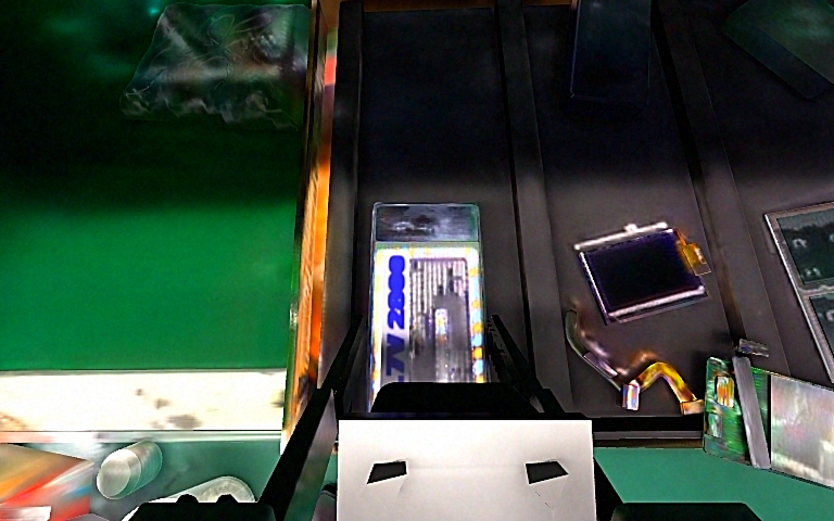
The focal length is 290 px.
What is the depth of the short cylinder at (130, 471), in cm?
21.6
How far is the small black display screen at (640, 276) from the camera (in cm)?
19.3
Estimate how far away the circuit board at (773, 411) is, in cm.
16.6
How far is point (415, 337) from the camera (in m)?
0.14
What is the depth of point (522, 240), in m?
0.19
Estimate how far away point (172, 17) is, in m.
0.30
